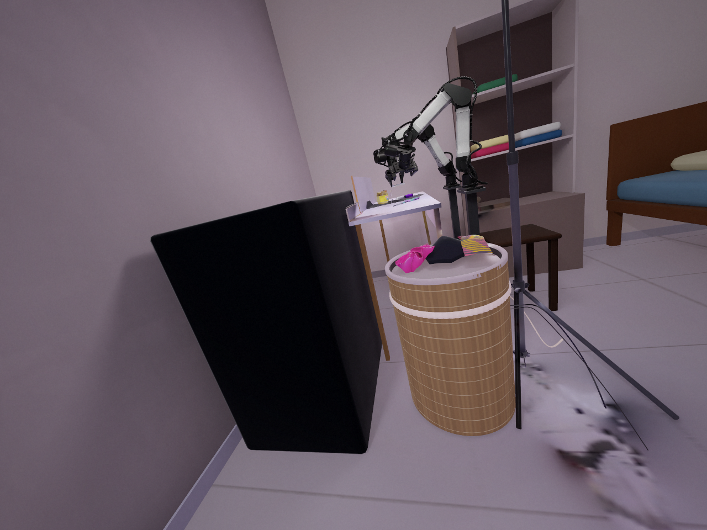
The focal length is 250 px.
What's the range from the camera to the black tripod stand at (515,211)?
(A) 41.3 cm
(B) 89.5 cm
B
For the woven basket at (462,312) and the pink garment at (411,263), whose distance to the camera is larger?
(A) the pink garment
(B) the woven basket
A
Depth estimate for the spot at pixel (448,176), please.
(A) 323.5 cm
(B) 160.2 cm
B
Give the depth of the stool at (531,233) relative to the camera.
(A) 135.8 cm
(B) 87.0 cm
A
